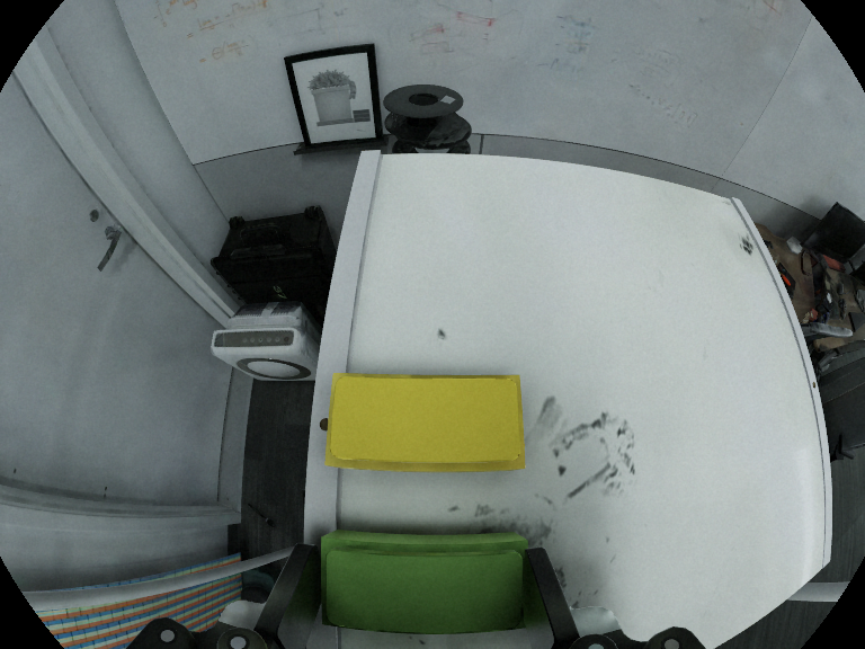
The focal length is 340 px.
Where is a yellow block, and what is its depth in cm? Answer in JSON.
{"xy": [483, 432], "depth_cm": 9.8}
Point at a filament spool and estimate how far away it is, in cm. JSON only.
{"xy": [420, 119], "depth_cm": 72.7}
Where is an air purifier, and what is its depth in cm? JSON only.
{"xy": [250, 329], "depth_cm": 115.8}
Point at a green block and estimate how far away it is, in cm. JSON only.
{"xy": [364, 598], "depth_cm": 7.5}
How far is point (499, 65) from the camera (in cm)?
75.5
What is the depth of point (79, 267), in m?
0.600
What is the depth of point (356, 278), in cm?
14.9
